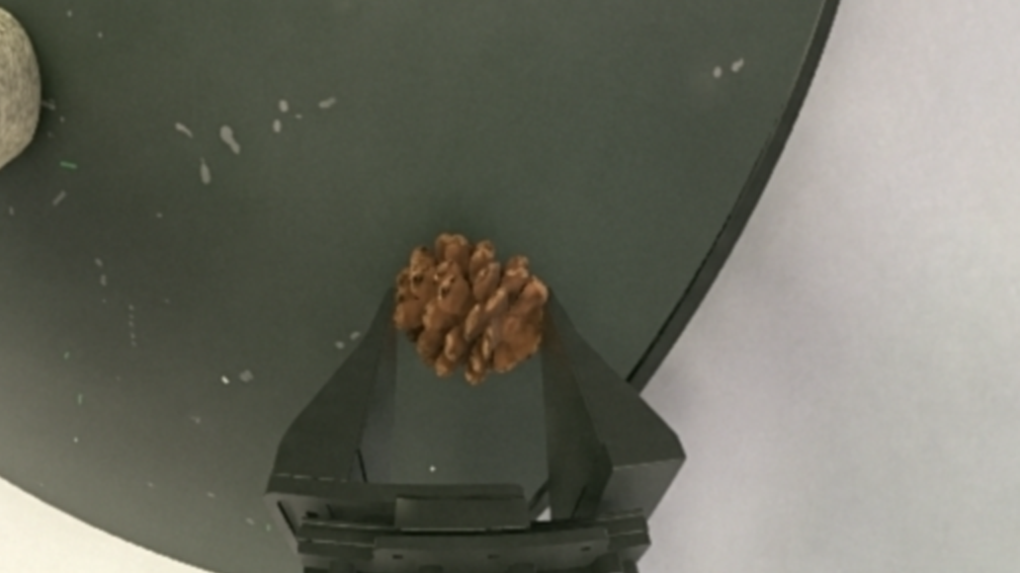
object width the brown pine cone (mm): 51
